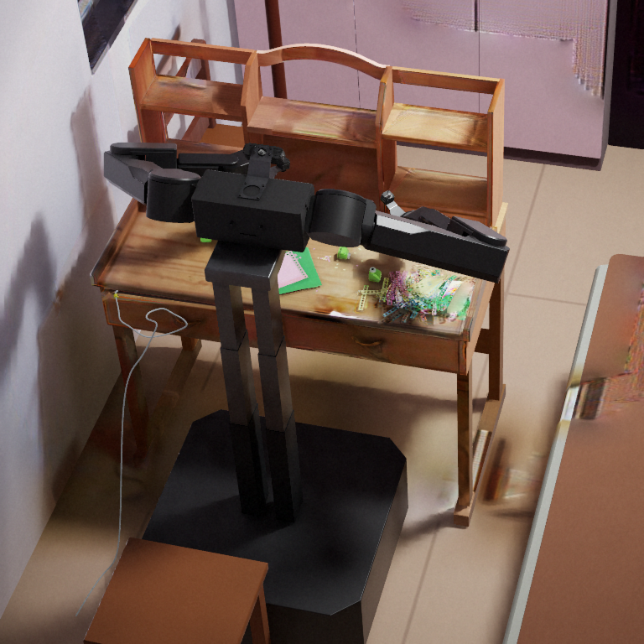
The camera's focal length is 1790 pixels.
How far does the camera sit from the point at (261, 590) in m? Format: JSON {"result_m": 4.38}
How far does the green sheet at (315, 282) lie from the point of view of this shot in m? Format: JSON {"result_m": 4.58}
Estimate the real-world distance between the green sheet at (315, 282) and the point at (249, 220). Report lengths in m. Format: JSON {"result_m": 0.54}
